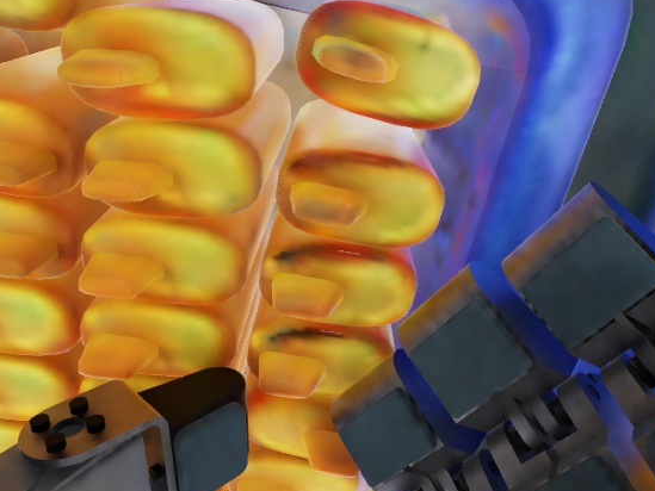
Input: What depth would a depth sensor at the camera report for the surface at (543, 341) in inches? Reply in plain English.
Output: The distance between the lens and the surface at (543, 341) is 4.8 inches.
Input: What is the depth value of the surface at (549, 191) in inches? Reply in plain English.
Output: In this image, the depth of the surface at (549, 191) is roughly 5.2 inches.
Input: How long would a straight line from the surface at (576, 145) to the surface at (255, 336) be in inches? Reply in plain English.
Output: A string stretched from the surface at (576, 145) to the surface at (255, 336) would measure 3.7 inches.
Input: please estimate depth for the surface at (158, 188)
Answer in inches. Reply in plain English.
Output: The surface at (158, 188) has a depth from the camera of 5.1 inches.
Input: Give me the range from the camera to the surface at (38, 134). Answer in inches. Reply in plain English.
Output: Along the camera's viewing axis, the surface at (38, 134) is 5.1 inches out.
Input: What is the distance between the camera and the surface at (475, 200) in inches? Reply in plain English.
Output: The surface at (475, 200) appears at a camera distance of 5.6 inches.
